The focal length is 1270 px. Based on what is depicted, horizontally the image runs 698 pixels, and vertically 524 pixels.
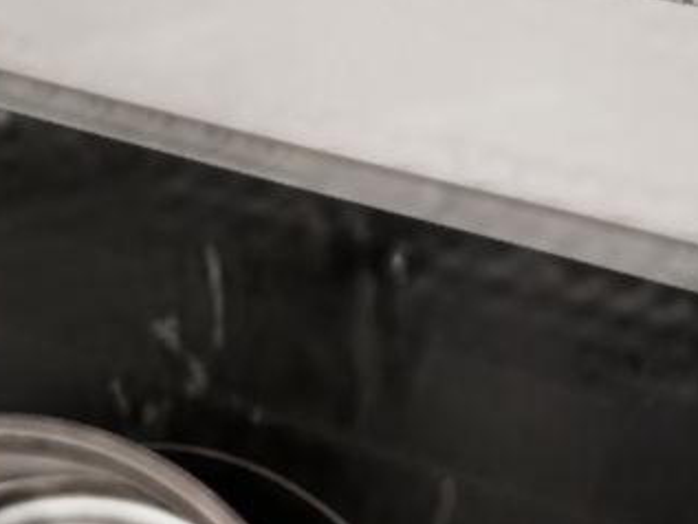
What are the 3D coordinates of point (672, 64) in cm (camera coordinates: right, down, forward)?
(4.8, -2.9, 18.4)

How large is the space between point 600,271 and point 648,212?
0.041 feet

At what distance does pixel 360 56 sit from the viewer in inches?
7.70

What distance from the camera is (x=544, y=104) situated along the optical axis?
187 millimetres

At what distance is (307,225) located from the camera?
186mm

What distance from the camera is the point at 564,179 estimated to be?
0.603 ft

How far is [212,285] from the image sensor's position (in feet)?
0.613

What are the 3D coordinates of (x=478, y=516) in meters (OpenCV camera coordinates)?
(0.017, 0.034, 0.171)

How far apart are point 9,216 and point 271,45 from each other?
0.049 m

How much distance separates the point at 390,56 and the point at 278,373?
5.2 cm

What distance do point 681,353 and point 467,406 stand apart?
0.030 meters

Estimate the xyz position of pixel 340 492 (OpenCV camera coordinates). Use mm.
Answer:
(-1, 31, 175)

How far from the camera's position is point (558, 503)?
0.554ft

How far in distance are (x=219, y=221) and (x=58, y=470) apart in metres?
0.042

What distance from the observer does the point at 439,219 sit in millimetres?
182

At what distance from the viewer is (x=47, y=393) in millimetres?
188

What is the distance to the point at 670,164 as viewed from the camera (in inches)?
7.12

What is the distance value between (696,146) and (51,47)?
0.343 feet
